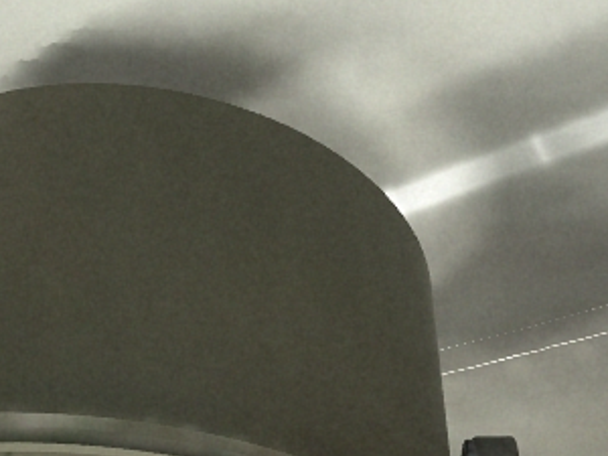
### camera to the surface at 359,446 longer than camera to the surface at 61,86? True or false?
False

### Now determine: the surface at 250,270 or the surface at 369,187, which is farther from the camera?
surface at 369,187

### Would the surface at 228,315 be more than 6 centimetres from the camera in this shot? True or false?
True

### If I'm looking through this camera, how far away is the surface at 369,73? (Unit: centimeters) Leave out the unit.
13.3

### Could you work out the distance between the surface at 250,270 and the surface at 61,86? (Unit: centimeters) Leave out the unit.
3.6

### I need to know if the surface at 100,148 is closer than 6 centimetres to the camera. True or false?
False

